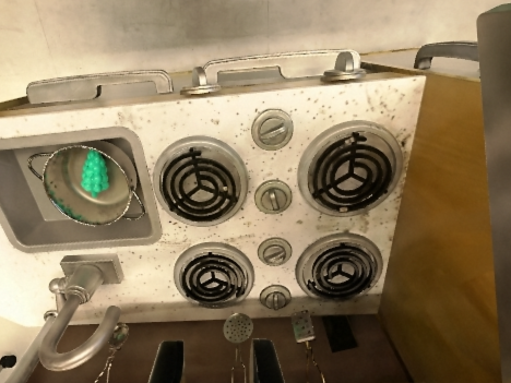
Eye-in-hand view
- sideways move needed to align with point (105, 112)?
1. left by 0.147 m
2. right by 0.147 m
- 1.
- Which is nearer to the fingers' tips: the tap spout seen at (74, 356) or the faucet seen at (91, 277)?
1. the faucet
2. the tap spout
- 2.
- how far forward must the claw go to be level with the metal utensil seen at (241, 324)
1. 0.345 m
2. 0.138 m
3. 0.218 m
4. 0.545 m
- 1.
